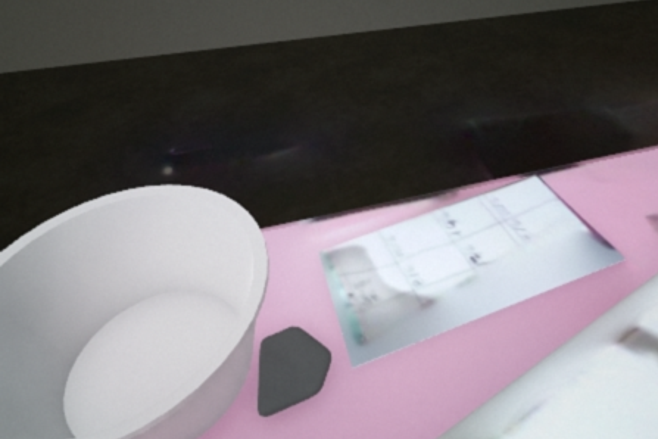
estimated width of the flat dark grey polygon at (292, 363) (meters):
0.032
true length of the printed paper sheet at (437, 282) (meters):
0.148
the flat dark grey polygon at (292, 363) depth (meters):
0.237
